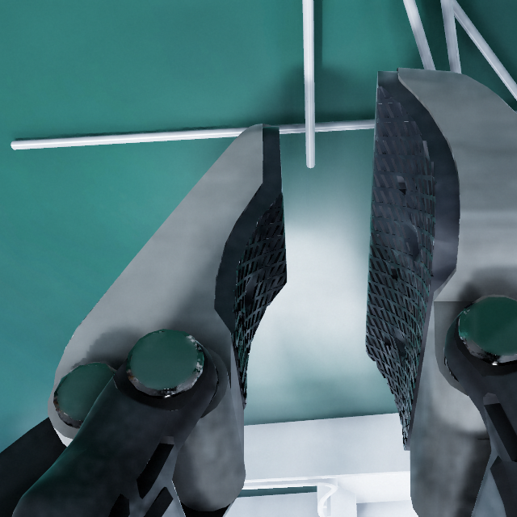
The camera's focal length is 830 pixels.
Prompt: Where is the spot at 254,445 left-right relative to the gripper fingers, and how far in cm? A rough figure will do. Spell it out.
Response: Two centimetres to the left.

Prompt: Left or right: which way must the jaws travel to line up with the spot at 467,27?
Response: Right.

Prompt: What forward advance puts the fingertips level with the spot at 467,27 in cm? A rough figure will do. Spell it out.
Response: One centimetre.

